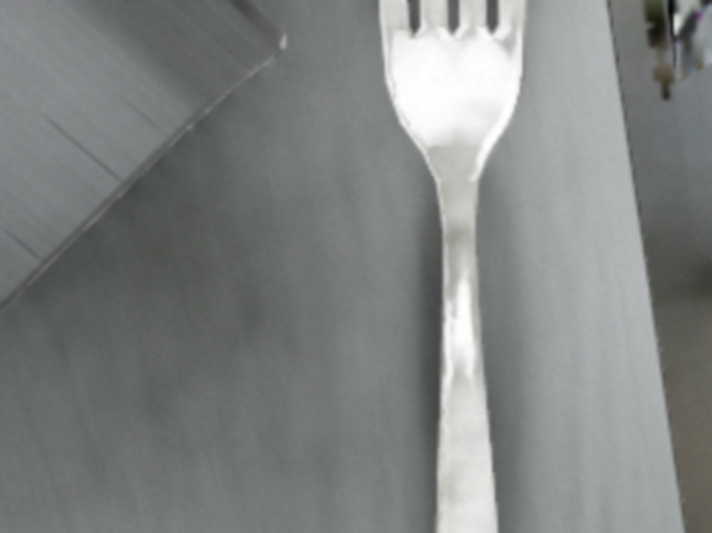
Could you estimate how far the silver utensil at (441, 100) is from the camera (millimeters)?
Answer: approx. 286 mm
From the camera, how far is point (320, 298) (millimeters)?
Answer: approx. 305 mm
Estimate the distance from the camera to point (83, 435). Measure in millimeters.
Answer: approx. 319 mm
Depth-wise, point (42, 284) or point (174, 89): which comes first?
Answer: point (174, 89)
So how far away from us is point (617, 190) in this picture (millimeters)?
Answer: approx. 293 mm
Find out if point (361, 380) is farther than 160 mm from the camera
Return a boolean.
Answer: true
